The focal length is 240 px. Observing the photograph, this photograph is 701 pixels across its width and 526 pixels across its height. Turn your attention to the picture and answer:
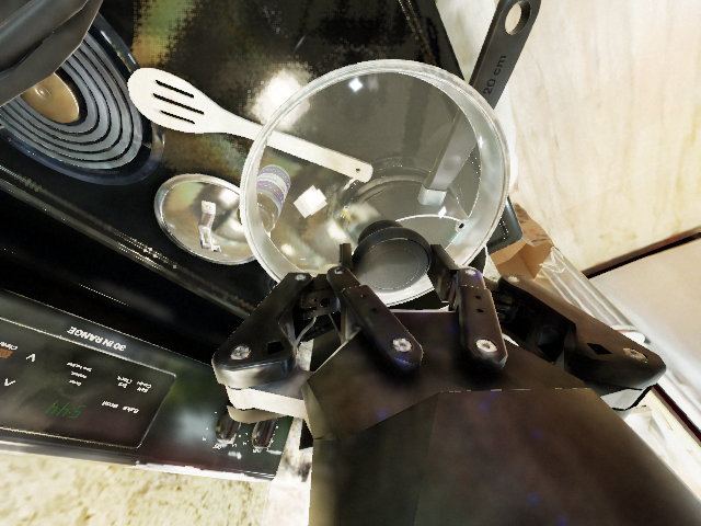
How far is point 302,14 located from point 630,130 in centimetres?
170.6

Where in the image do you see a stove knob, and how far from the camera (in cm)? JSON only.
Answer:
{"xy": [222, 431], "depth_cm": 41.3}

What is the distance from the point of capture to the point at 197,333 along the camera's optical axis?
0.482 meters

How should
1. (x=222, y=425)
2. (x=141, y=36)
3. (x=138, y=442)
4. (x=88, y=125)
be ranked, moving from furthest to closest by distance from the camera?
1. (x=222, y=425)
2. (x=138, y=442)
3. (x=88, y=125)
4. (x=141, y=36)

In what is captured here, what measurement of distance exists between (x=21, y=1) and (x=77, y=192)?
23.5cm

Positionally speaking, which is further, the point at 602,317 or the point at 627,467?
the point at 602,317

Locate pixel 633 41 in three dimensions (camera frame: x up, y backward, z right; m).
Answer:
(0.862, -0.952, 1.101)

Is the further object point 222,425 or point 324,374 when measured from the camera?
point 222,425

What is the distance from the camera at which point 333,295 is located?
120 mm

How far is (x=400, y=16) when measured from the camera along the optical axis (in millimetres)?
253

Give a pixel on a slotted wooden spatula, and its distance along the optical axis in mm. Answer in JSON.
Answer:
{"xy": [137, 87], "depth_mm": 279}

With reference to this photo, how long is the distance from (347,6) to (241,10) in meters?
0.107

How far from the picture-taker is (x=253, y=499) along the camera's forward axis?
49.4 centimetres

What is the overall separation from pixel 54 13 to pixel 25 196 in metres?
0.508

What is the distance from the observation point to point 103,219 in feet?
1.334

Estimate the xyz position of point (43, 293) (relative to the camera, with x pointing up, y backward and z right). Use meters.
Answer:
(-0.045, -0.365, -0.458)

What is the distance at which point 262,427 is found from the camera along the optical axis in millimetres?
460

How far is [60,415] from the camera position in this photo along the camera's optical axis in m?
0.303

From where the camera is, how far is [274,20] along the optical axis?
0.829ft
